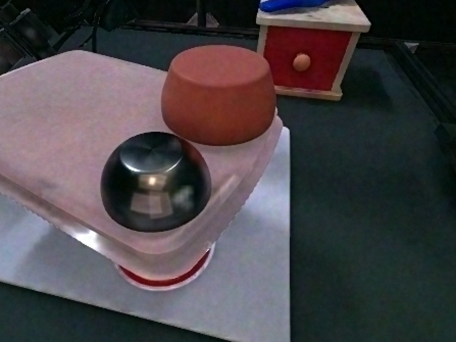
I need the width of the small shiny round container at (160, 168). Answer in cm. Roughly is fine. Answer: 5 centimeters
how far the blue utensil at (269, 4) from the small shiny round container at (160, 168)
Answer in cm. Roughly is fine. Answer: 38 centimeters
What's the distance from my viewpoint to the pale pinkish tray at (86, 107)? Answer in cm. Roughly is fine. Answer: 17 centimeters
